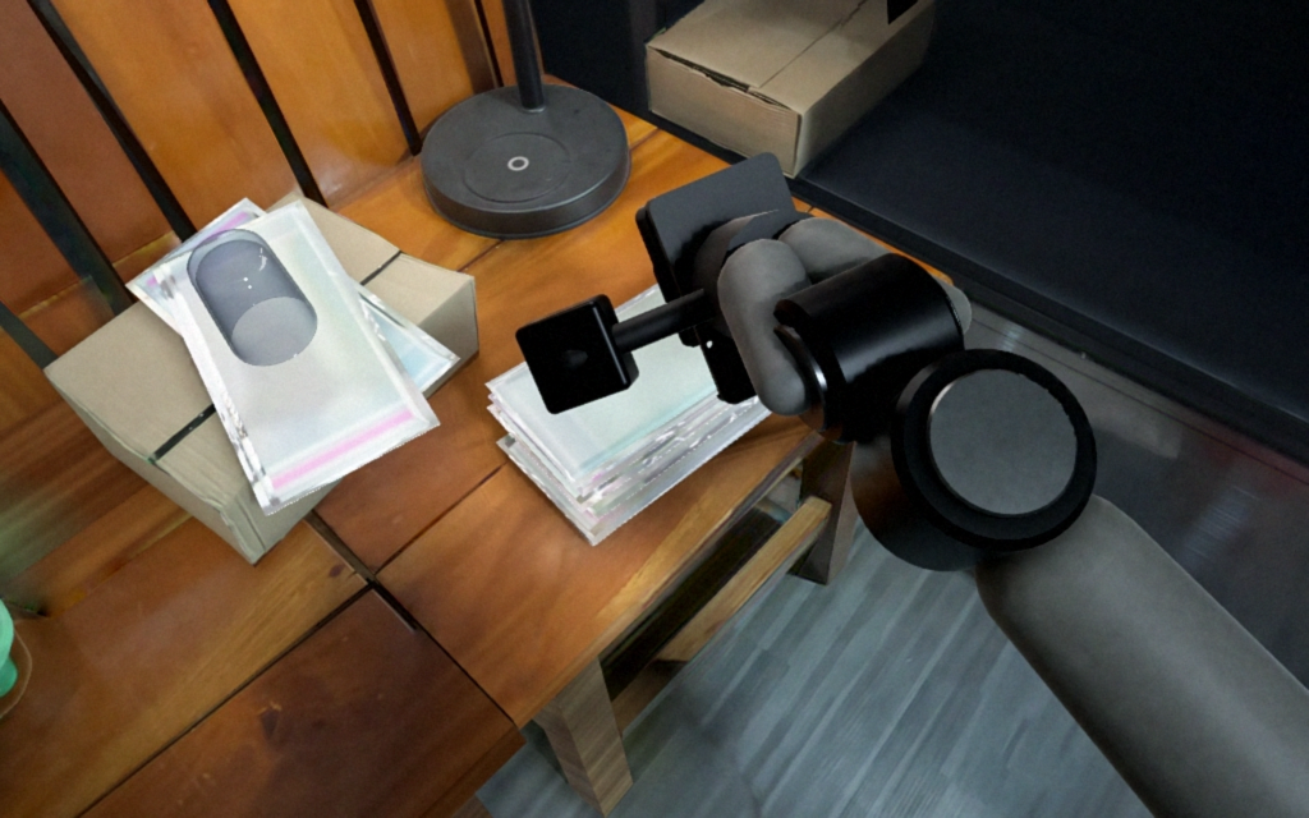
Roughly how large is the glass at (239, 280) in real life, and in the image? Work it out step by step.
Actual size ≈ 7.6 cm
Endpoints: (210, 236), (291, 357)
Apparent size = √((291 - 210)² + (357 - 236)²) = 146 px
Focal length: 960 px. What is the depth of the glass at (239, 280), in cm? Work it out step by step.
Depth = focal length · actual size / apparent size = 960 · 7.6 / 146 = 50.0 cm
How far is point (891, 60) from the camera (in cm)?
80.5
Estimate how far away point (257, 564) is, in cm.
57.4
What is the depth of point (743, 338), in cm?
35.9
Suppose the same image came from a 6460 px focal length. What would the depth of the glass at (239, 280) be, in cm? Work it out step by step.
Depth = focal length · actual size / apparent size = 6460 · 7.6 / 146 = 336.3 cm
